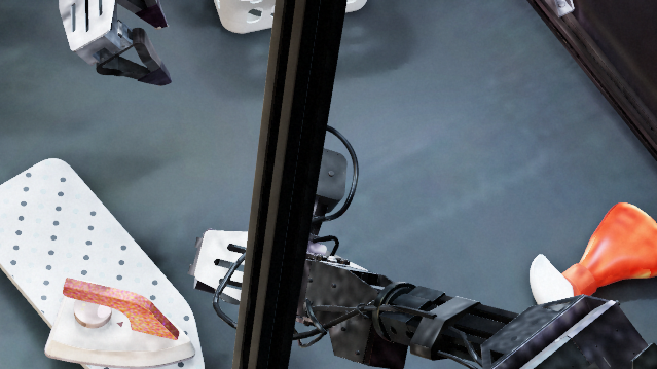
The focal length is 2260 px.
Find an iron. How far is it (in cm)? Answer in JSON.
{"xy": [90, 307], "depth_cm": 199.1}
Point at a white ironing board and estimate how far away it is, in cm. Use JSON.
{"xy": [45, 245], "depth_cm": 206.2}
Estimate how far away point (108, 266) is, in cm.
205.4
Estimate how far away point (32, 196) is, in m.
2.09
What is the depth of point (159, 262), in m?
2.09
